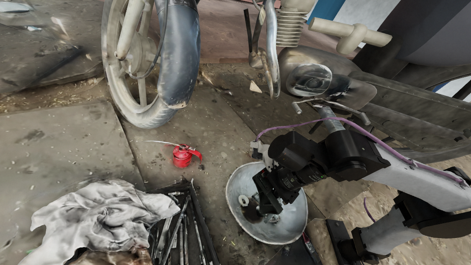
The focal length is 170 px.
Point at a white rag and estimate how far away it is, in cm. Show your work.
Position in the image: (76, 216)
Edge pixels: (79, 189), (97, 251)
Apparent size = sqrt((97 - 79)^2 + (251 - 189)^2) = 65 px
Physical size: about 17.7 cm
Depth = focal length * physical size / apparent size = 170 * 17.7 / 65 = 46.3 cm
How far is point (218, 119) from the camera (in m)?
0.901
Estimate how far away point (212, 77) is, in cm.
120.9
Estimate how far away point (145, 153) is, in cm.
68.5
